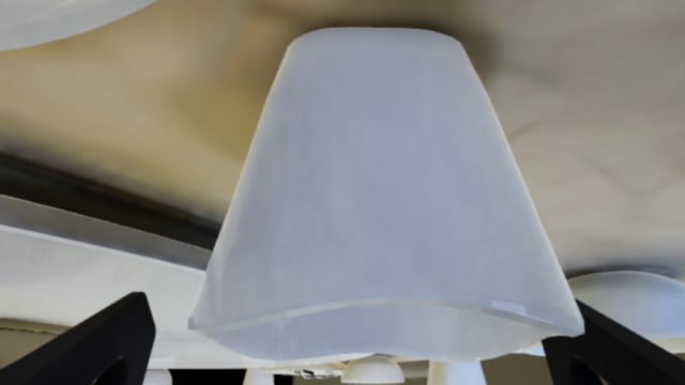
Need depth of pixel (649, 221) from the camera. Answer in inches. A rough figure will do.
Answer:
about 8 in
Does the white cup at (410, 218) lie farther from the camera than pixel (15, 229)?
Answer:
no
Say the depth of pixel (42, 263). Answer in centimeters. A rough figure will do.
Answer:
about 17 cm
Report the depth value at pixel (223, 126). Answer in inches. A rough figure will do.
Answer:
about 5 in
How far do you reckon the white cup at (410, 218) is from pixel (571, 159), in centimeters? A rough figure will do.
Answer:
about 11 cm
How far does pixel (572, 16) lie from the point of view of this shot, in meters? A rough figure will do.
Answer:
about 0.10 m
